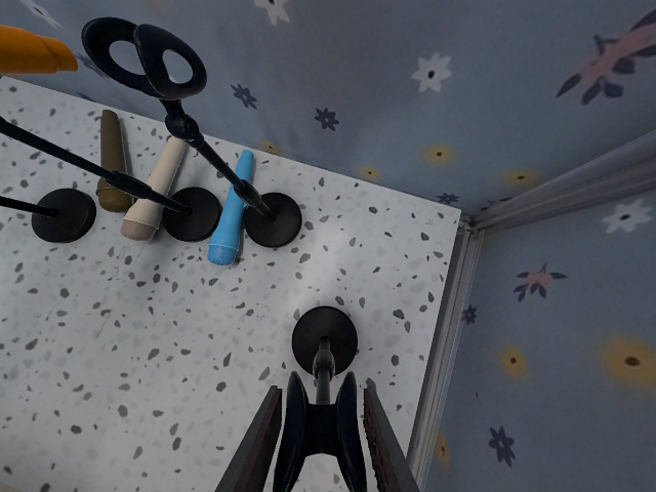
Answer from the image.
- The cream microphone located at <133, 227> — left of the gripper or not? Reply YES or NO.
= YES.
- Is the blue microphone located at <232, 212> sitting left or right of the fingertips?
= left
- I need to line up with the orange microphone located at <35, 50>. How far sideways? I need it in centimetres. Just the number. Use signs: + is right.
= -24.1
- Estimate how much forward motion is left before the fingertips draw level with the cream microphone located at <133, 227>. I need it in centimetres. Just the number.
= 22.3
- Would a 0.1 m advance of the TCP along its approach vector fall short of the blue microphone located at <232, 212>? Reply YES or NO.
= YES.
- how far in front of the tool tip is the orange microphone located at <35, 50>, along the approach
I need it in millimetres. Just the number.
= 32
